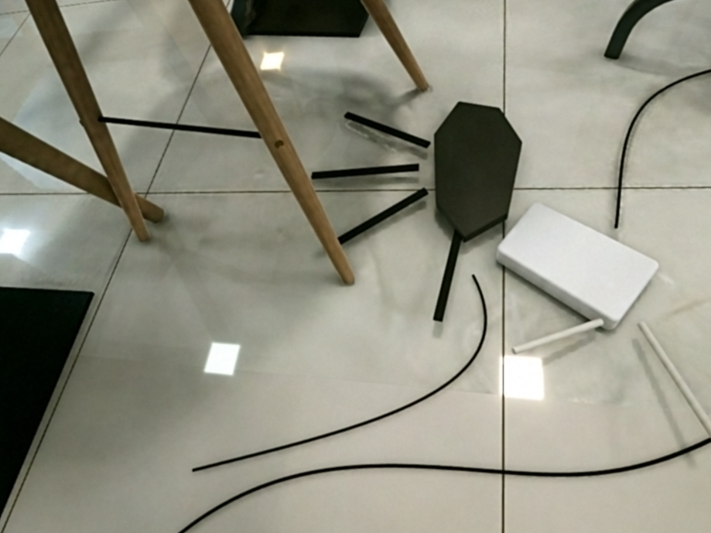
Estimate how far the white router at (556, 245) lies from the black cable at (630, 467) in the physical scene. I need it in inches. Roughly is fine. Just the number.

10

Work out how far the spot at (693, 288) is from the spot at (506, 316). I need it in inches. Roughly is fine. Just the number.

9

In this picture, how far from the camera is the white router at (556, 245), in inches? Roughly is fine. Just the number.

23

